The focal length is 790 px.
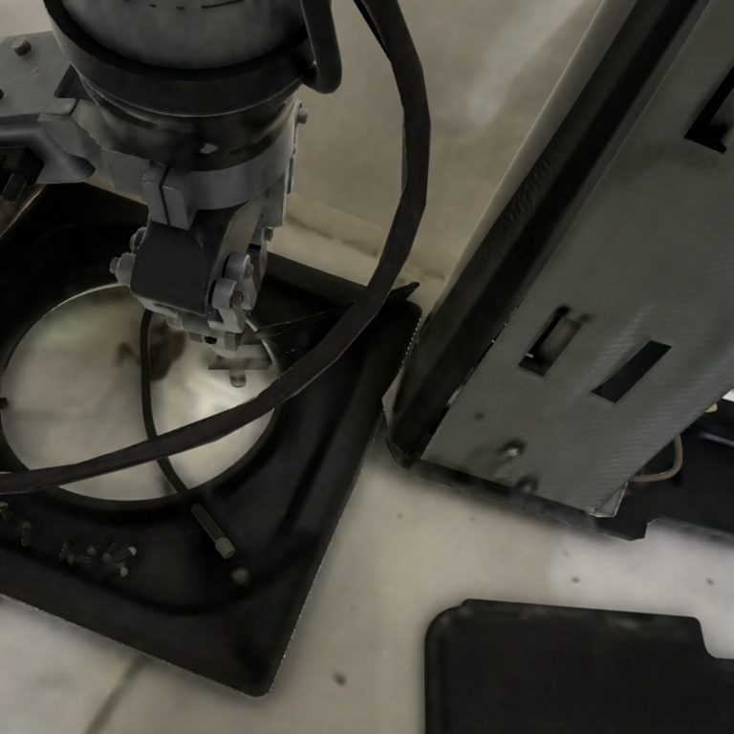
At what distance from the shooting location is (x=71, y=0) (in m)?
0.171

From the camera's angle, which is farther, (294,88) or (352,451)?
(352,451)

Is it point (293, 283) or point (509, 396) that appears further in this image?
point (293, 283)

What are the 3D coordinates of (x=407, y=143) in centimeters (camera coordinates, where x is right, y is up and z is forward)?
(0.8, 4.6, 16.1)

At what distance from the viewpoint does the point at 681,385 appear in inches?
10.04

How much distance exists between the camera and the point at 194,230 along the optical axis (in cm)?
23.7

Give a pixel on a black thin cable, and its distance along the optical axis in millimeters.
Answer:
[142,335], 378 millimeters

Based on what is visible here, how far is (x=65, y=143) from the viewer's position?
9.07 inches

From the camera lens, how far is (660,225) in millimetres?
209

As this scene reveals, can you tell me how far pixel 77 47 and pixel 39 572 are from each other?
0.687ft

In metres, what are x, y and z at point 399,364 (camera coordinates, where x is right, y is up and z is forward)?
(0.016, 0.001, 0.390)

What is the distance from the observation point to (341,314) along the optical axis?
0.385 m

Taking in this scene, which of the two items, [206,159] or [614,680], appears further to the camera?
[614,680]

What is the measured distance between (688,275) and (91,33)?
0.165m

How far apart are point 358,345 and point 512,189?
0.470 ft

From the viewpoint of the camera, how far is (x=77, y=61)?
0.181 meters

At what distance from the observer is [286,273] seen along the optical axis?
0.411 m

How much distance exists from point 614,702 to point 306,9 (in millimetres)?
280
